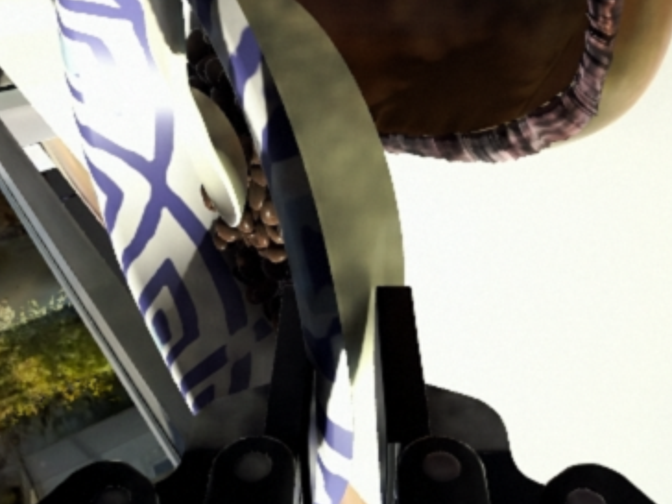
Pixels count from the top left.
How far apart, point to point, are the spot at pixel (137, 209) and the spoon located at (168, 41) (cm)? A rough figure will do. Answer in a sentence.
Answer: The straight-line distance between the spot at pixel (137, 209) and the spoon located at (168, 41) is 11 cm.
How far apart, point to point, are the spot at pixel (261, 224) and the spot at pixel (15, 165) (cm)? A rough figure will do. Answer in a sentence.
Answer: The straight-line distance between the spot at pixel (261, 224) and the spot at pixel (15, 165) is 114 cm.
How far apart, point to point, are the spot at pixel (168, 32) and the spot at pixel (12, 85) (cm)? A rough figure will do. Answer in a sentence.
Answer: The straight-line distance between the spot at pixel (168, 32) and the spot at pixel (12, 85) is 165 cm.
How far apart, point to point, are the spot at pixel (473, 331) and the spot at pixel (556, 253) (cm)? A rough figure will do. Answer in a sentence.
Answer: The straight-line distance between the spot at pixel (473, 331) and the spot at pixel (556, 253) is 8 cm.
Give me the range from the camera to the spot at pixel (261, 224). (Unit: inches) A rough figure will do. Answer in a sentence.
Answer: Along the camera's viewing axis, the spot at pixel (261, 224) is 8 in out.
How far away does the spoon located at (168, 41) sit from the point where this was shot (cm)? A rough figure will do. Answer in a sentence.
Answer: Measured from the camera, the spoon located at (168, 41) is 12 cm away.
